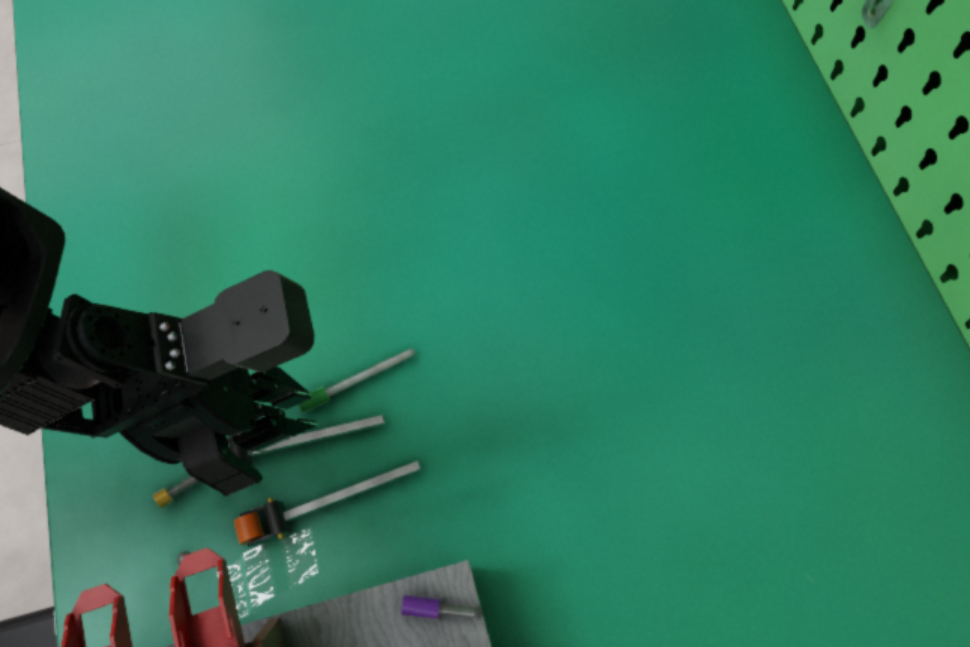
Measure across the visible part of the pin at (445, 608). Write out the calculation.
Actual span ~ 5.7 cm
Endpoints: (402, 604), (477, 612)
Apparent span = sqrt((477 - 402)**2 + (612 - 604)**2) = 75 px
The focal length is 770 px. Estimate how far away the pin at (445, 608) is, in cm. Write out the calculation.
Depth = focal length * actual span / apparent span = 770 * 5.7 / 75 = 58.5 cm
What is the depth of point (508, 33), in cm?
89.1
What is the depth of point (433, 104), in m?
0.860
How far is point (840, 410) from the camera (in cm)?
72.1
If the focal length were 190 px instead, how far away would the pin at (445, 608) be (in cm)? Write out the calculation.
Depth = focal length * actual span / apparent span = 190 * 5.7 / 75 = 14.4 cm
